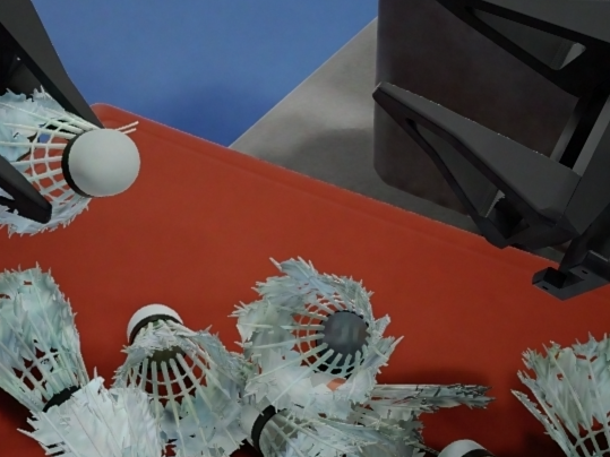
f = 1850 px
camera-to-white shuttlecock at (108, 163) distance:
69.9 cm
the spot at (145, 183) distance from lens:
94.0 cm
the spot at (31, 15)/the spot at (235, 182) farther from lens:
The spot at (235, 182)
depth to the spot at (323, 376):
79.6 cm
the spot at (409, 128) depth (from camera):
67.1 cm
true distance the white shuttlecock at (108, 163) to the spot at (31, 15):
8.4 cm
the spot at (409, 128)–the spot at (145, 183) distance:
29.5 cm
